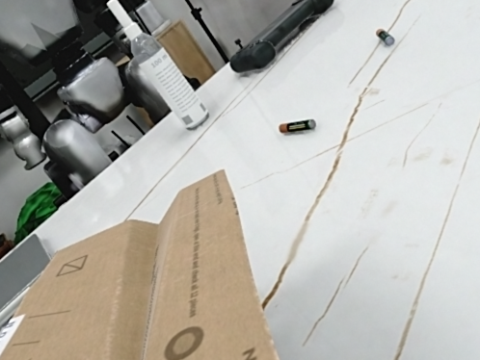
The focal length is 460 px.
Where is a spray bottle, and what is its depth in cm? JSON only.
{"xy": [168, 81], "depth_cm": 66.4}
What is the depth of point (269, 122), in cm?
54.2
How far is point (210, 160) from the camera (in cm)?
55.6
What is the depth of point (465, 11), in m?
0.473
